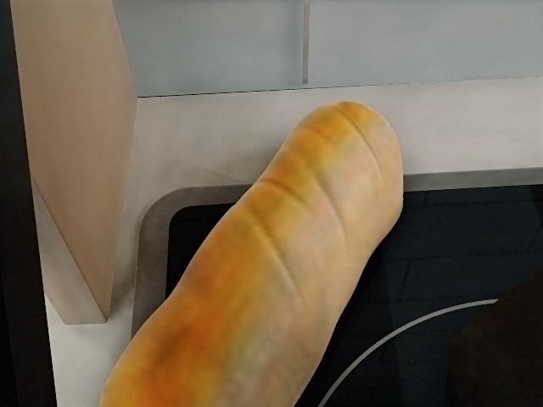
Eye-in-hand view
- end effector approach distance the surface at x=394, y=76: 3.8 in
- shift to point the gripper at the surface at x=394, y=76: 1.7 in right and 1.5 in up
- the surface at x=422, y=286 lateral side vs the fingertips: right
